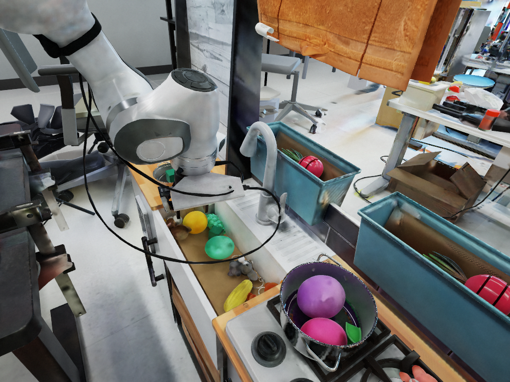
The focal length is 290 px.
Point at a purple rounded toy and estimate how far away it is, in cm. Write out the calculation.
Position in the image: (325, 291)
Opposite edges: (296, 295), (345, 297)
Size in the image = √((345 - 296)² + (297 - 295)²) = 49 px
True size ≈ 6.9 cm
Depth = focal length × true size / size in the image = 290 × 6.9 / 49 = 40.8 cm
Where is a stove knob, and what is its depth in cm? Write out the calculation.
Position in the image: (270, 347)
Opposite edges: (255, 347), (281, 347)
Size in the image = 281 - 255 = 26 px
True size ≈ 3.6 cm
Depth = focal length × true size / size in the image = 290 × 3.6 / 26 = 40.2 cm
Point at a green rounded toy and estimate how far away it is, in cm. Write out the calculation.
Position in the image: (214, 245)
Opposite edges: (204, 247), (233, 247)
Size in the image = 233 - 204 = 29 px
True size ≈ 6.6 cm
Depth = focal length × true size / size in the image = 290 × 6.6 / 29 = 66.0 cm
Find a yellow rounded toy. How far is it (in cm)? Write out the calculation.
Position in the image: (200, 220)
Opposite edges: (189, 212), (202, 231)
Size in the image = √((202 - 189)² + (231 - 212)²) = 23 px
True size ≈ 5.7 cm
Depth = focal length × true size / size in the image = 290 × 5.7 / 23 = 71.9 cm
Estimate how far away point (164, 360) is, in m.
0.94
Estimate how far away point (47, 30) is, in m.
0.29
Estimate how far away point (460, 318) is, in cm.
36.3
